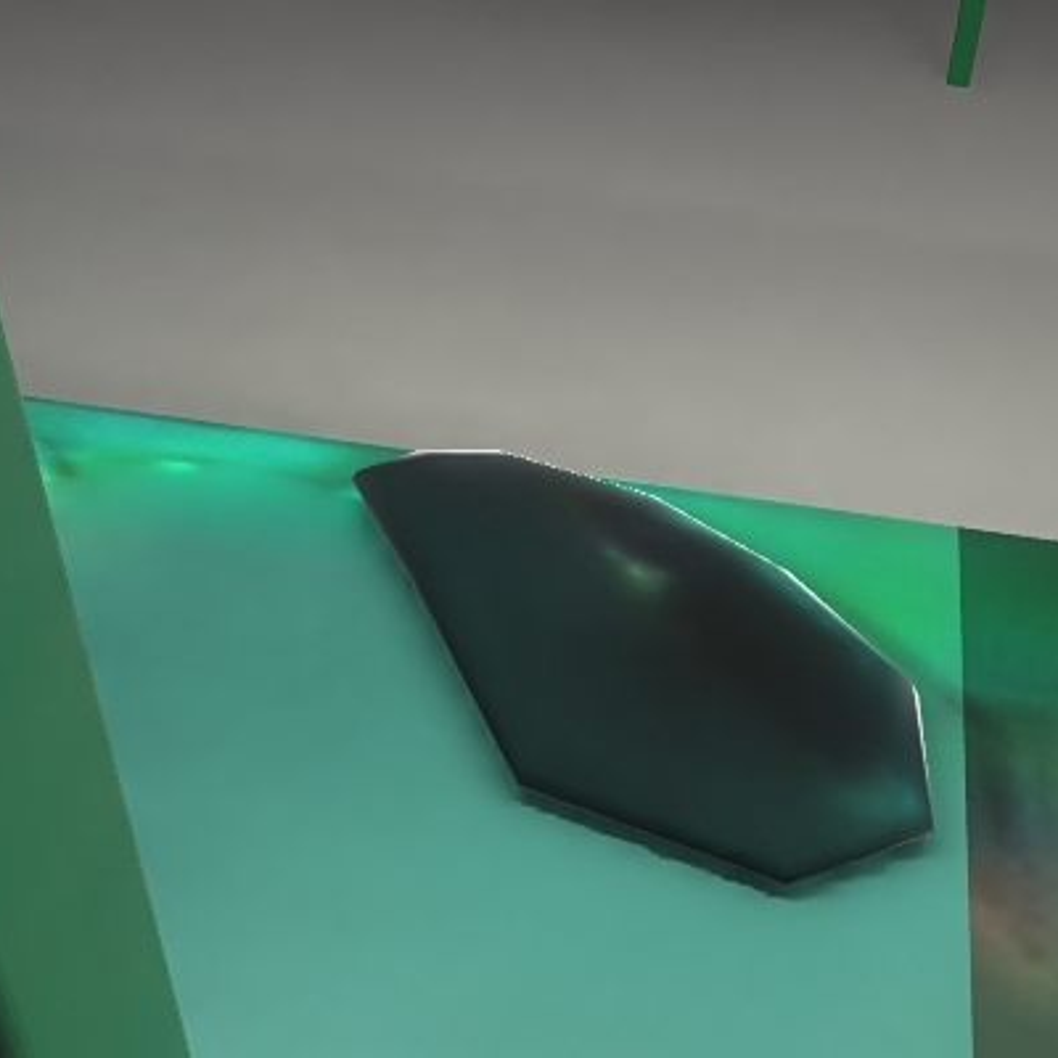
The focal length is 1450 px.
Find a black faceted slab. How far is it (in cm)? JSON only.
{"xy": [646, 718], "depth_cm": 48.8}
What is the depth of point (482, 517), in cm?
56.4
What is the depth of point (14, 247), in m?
2.251
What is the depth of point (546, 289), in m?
2.246
